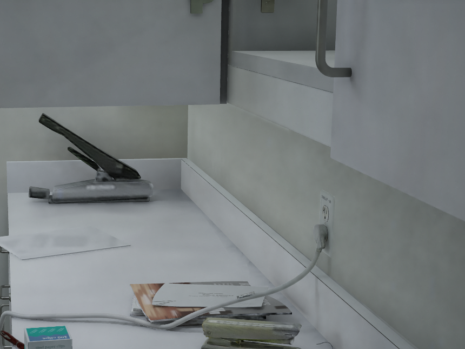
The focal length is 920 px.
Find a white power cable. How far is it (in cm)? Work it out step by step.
Location: (319, 236)
Edge pixels: (316, 262), (320, 224)
Size in the image = sqrt((320 - 316)^2 + (262 - 224)^2) = 38 px
Actual size: about 7.4 cm
Depth = focal length * actual size / size in the image = 920 * 7.4 / 38 = 179.2 cm
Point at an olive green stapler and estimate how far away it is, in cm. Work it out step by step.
Location: (227, 338)
Edge pixels: (203, 334), (293, 341)
Size in the image = sqrt((293 - 203)^2 + (341 - 334)^2) = 90 px
Actual size: about 15.7 cm
Depth = focal length * actual size / size in the image = 920 * 15.7 / 90 = 160.5 cm
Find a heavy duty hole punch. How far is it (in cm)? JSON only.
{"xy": [111, 189], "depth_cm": 287.8}
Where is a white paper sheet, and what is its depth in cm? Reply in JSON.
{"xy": [56, 243], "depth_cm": 238.6}
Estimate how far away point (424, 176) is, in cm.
61.8
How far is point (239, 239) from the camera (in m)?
2.331
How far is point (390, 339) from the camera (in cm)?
142.5
